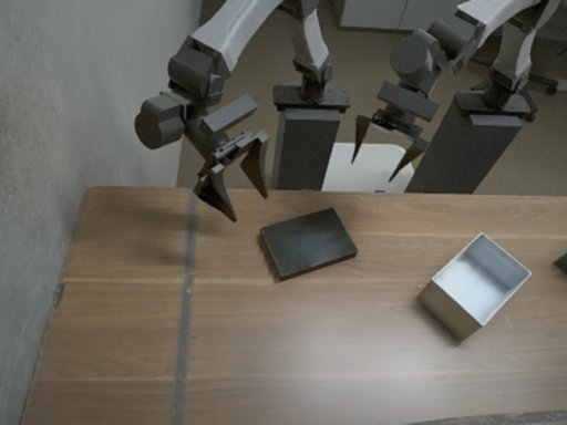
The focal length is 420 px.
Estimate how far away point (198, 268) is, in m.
0.803
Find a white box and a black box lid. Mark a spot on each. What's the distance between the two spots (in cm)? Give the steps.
White box: pixel (478, 290), depth ≈ 83.1 cm
Black box lid: pixel (291, 259), depth ≈ 80.7 cm
Gap across the image ≈ 37.2 cm
Depth gap = 83.1 − 80.7 = 2.4 cm
Distance = √(gap across the image² + depth gap²) = √(37.2² + 2.4²) = 37.3 cm
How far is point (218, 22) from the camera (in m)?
0.641
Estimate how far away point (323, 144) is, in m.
1.149
